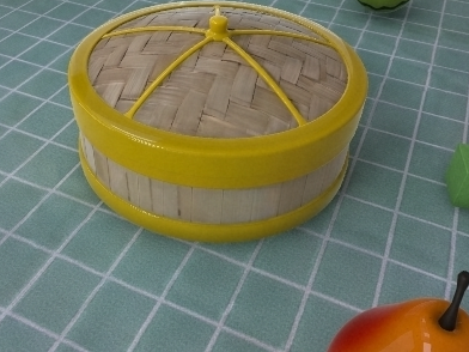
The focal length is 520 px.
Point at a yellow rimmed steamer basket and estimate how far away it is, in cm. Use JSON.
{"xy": [176, 216], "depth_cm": 34.3}
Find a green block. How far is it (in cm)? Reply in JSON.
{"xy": [464, 178], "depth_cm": 36.3}
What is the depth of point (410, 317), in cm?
21.3
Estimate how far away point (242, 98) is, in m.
0.33
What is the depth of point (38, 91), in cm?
49.2
